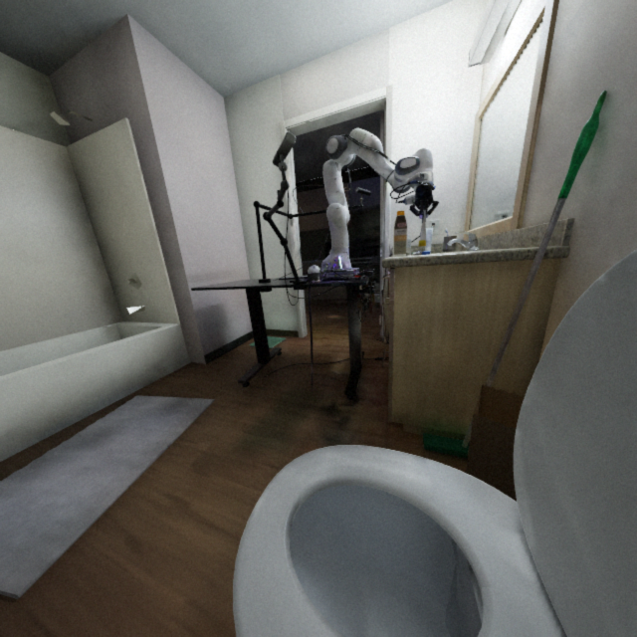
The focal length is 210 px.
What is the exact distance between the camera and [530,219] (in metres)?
0.867

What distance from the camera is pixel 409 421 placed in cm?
104.1

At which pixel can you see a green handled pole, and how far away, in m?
[590,133], 0.572 m

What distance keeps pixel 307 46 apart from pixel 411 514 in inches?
108.78

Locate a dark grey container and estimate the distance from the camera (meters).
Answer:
(397, 243), 0.961 meters

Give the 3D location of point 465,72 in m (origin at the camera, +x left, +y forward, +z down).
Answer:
(-1.012, 1.466, -1.698)

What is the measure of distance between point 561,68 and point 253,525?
156.7 centimetres

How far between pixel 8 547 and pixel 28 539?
0.152 feet

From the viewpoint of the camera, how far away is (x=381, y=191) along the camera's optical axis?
1.972 metres

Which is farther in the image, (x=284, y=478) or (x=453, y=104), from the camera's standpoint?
(x=453, y=104)

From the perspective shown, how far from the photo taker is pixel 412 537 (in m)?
0.439

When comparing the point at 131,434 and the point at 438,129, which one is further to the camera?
the point at 438,129

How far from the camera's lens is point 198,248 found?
1.869 m

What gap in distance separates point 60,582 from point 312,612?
91.8cm

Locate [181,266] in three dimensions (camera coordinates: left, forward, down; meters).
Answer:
(1.133, 1.760, -0.432)

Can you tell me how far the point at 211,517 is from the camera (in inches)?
30.03

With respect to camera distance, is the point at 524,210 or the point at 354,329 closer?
the point at 524,210

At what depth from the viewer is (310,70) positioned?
69.47 inches

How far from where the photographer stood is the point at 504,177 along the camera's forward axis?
3.587 ft
